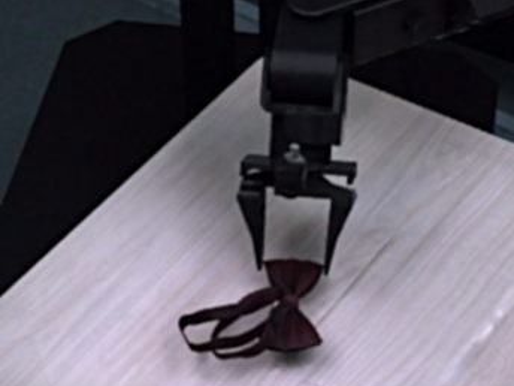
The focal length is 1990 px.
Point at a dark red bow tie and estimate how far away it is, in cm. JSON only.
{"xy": [286, 328], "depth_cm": 176.2}
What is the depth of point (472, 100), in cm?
269.4
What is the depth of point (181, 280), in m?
1.842
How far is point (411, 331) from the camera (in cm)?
180.3
